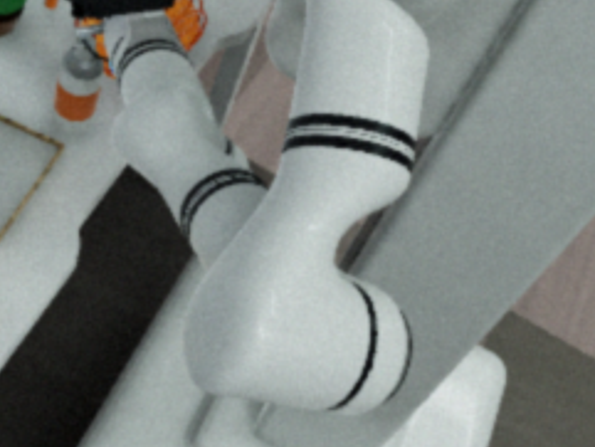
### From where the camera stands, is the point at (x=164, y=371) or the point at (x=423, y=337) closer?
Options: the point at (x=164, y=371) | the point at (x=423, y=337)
the point at (x=423, y=337)

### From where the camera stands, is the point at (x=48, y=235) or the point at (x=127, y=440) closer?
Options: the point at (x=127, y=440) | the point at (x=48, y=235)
the point at (x=48, y=235)

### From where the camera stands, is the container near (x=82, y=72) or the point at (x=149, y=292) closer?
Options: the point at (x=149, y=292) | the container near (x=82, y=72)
the container near (x=82, y=72)

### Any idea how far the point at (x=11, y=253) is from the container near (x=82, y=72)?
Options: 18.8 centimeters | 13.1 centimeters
18.8 centimeters

